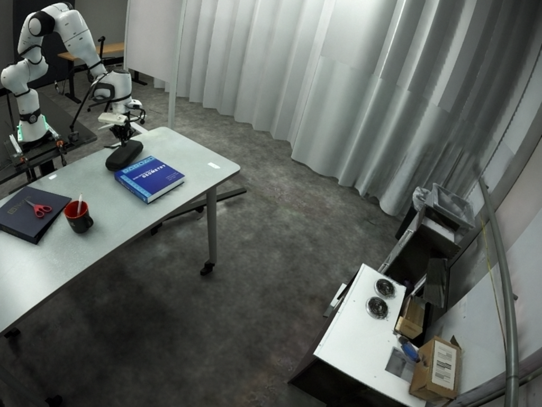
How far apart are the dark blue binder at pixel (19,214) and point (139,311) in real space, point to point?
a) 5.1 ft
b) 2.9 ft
b

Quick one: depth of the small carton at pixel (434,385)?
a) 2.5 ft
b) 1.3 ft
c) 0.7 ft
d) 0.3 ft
a

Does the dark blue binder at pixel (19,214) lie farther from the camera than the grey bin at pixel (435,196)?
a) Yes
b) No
b

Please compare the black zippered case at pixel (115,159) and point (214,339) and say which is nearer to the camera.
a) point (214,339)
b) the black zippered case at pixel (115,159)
b

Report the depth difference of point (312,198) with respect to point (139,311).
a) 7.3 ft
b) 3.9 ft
b

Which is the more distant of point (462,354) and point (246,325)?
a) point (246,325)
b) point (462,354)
a

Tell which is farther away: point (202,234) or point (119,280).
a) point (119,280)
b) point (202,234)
b

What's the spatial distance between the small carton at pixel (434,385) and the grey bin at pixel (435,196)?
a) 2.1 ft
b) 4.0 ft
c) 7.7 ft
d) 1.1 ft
b

